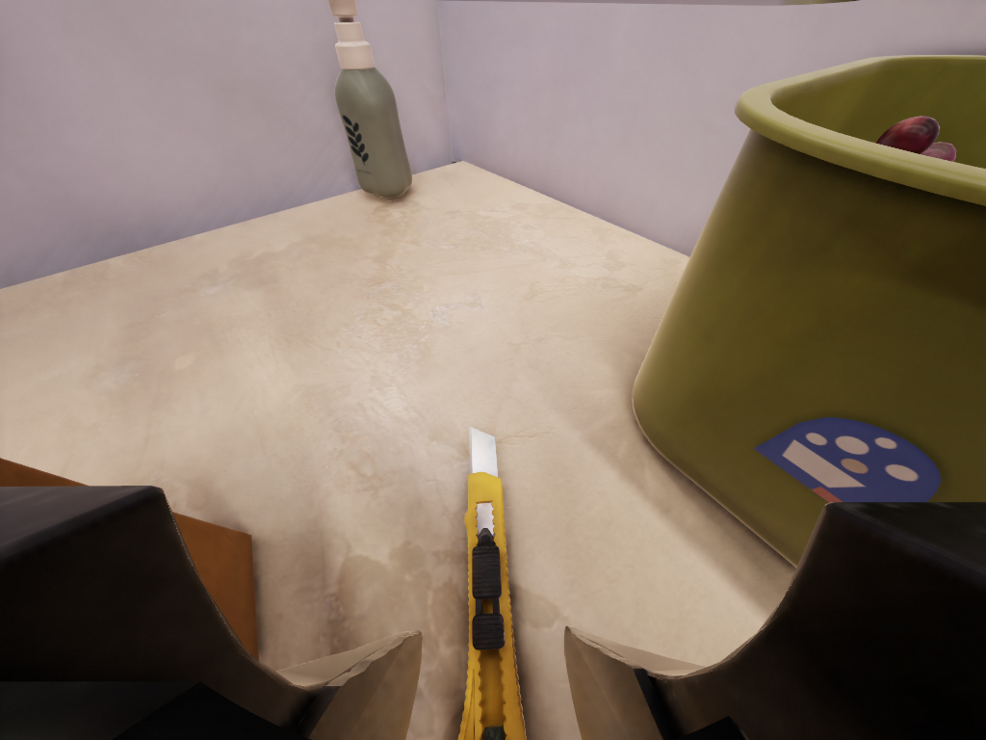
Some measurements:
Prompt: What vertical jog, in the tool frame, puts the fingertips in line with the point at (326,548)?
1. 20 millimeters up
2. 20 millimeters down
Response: 2

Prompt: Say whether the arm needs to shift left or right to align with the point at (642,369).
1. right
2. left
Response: 1

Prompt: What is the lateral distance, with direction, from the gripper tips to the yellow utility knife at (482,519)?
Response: 6 millimeters left

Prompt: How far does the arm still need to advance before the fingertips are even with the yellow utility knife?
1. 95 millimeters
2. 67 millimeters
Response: 2

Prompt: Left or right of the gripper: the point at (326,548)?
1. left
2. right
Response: 1

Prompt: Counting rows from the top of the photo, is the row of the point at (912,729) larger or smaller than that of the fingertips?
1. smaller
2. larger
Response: 2

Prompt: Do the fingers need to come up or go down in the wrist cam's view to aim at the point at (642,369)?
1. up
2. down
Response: 1

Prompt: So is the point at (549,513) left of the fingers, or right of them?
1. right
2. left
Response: 1

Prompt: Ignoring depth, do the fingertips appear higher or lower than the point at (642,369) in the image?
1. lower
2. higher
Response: 1

